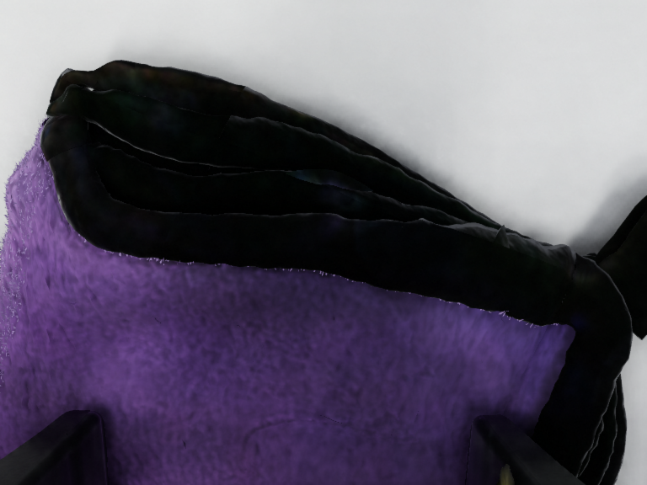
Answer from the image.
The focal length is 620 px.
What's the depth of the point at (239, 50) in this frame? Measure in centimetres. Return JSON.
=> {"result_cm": 11.7}
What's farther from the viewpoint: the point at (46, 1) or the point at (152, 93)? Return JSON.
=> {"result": "point at (46, 1)"}
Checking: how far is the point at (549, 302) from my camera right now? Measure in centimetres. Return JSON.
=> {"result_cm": 10.0}
